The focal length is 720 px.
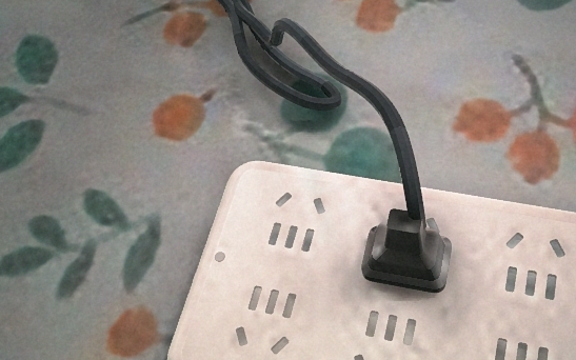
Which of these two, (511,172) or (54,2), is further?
(54,2)

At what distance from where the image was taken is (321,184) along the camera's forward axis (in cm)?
27.4

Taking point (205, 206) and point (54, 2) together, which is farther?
point (54, 2)

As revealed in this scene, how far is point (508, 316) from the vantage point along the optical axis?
9.42 inches

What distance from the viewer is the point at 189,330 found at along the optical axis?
0.26 metres

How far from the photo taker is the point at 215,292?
0.26m

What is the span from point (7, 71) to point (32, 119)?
38 millimetres

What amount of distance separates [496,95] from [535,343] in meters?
0.12

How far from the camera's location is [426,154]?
0.31 m

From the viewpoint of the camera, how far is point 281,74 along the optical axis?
34.2 centimetres

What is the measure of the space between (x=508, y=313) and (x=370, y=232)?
53mm

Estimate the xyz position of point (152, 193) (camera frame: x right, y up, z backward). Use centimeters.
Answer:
(-6.1, -0.6, -32.2)

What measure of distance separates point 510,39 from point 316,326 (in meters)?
0.17

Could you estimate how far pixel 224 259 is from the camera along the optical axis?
0.871ft

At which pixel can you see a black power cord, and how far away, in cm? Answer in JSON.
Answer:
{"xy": [238, 13], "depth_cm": 33.4}

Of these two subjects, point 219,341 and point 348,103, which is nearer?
point 219,341

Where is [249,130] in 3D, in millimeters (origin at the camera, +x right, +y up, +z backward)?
(-18, 23, -330)

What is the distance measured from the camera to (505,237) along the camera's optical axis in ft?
0.83
